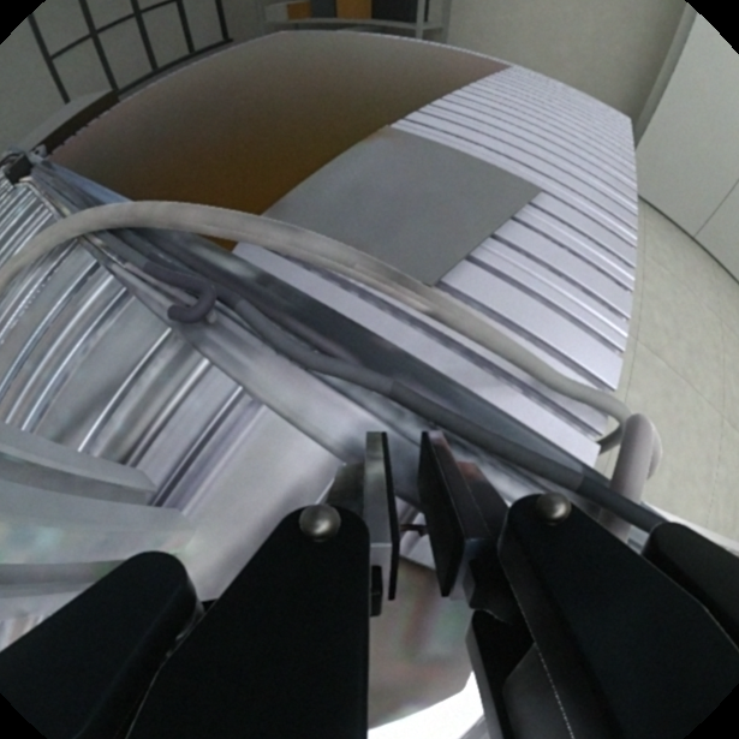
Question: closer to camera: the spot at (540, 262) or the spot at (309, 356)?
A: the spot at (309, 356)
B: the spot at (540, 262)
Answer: A

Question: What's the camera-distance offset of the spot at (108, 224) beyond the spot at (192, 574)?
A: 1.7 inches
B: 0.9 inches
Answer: A

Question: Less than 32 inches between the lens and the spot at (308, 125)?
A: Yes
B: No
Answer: A

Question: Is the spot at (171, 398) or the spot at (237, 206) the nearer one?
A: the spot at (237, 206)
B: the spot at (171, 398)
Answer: B

